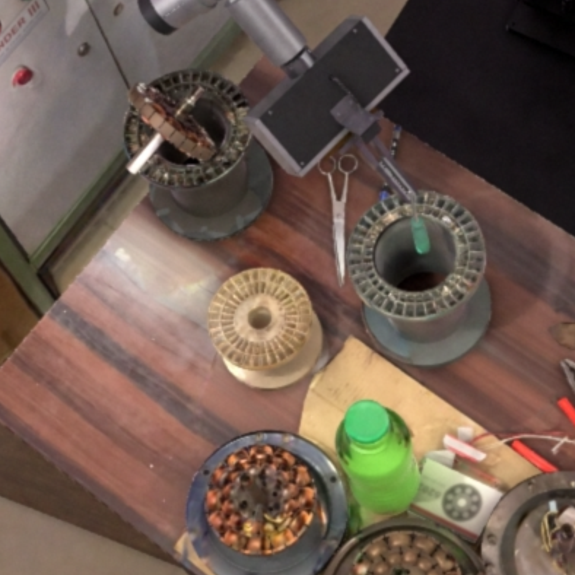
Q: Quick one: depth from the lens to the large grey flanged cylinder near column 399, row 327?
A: 2.07 metres.
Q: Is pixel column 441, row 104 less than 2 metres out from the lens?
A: No.
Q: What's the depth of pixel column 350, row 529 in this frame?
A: 2.02 metres.
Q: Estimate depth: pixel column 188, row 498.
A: 2.02 metres.
